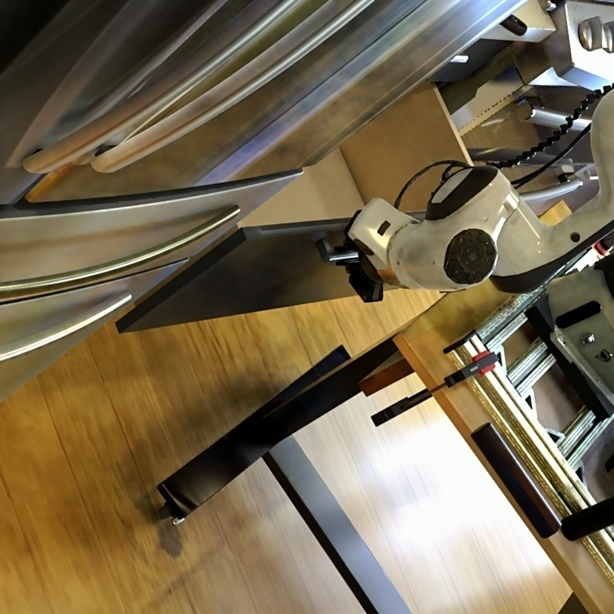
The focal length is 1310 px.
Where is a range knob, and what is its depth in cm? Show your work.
Location: (590, 26)
Opposite edges: (587, 18), (595, 50)
Size in the image = √((595 - 587)² + (50 - 18)²) = 33 px
Real size ≈ 5.4 cm
Distance from the camera = focal length × real size / size in the image = 1310 × 5.4 / 33 = 214.4 cm
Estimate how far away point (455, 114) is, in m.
2.312
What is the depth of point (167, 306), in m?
1.892
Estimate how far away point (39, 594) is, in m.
2.103
